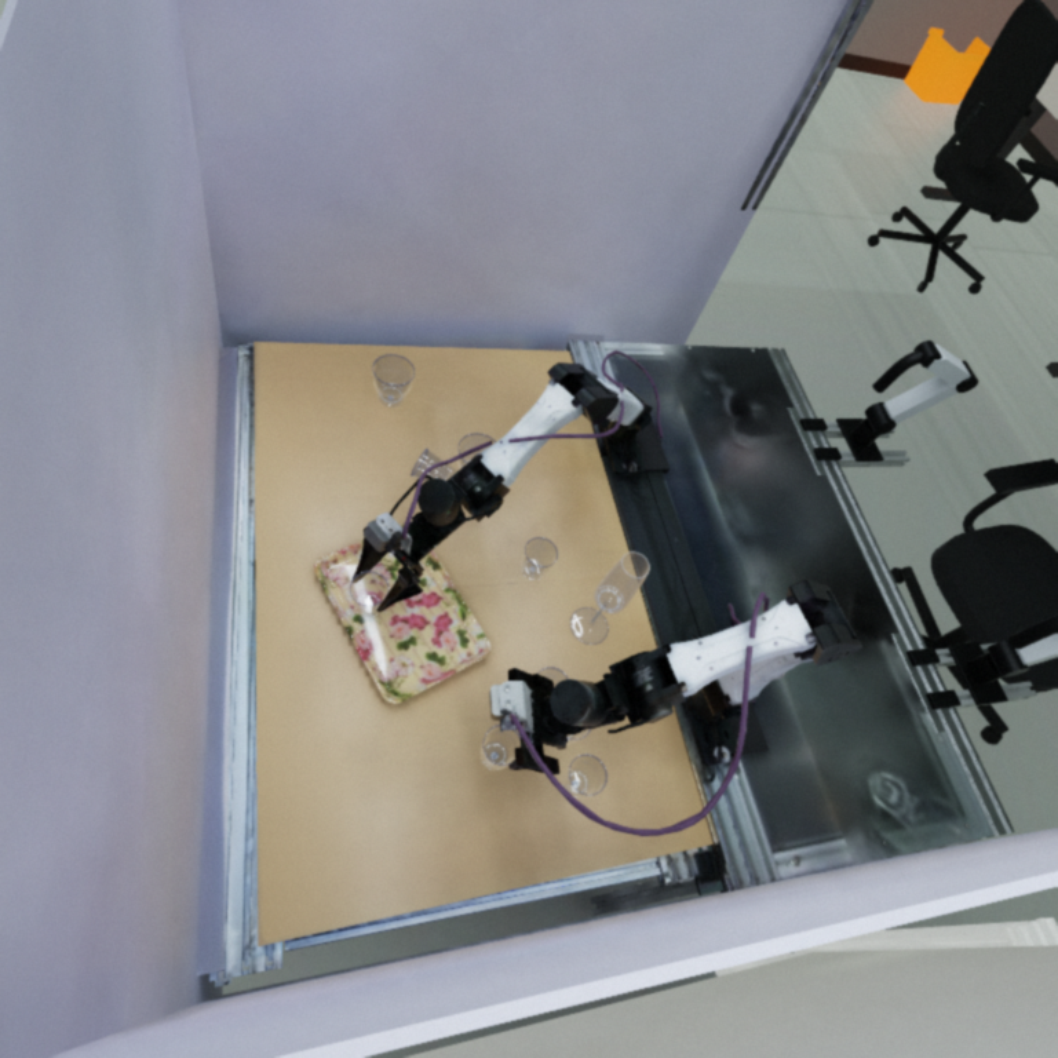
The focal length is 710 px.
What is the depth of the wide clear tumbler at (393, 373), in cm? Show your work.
Real size ~ 10.7 cm
Opposite edges: (393, 354), (393, 407)
Apparent size = 407 - 354 = 53 px
Distance from the camera = focal length * real size / apparent size = 710 * 10.7 / 53 = 143.3 cm
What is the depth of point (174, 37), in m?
0.978
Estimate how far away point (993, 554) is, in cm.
208.4
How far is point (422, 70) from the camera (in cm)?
115.0
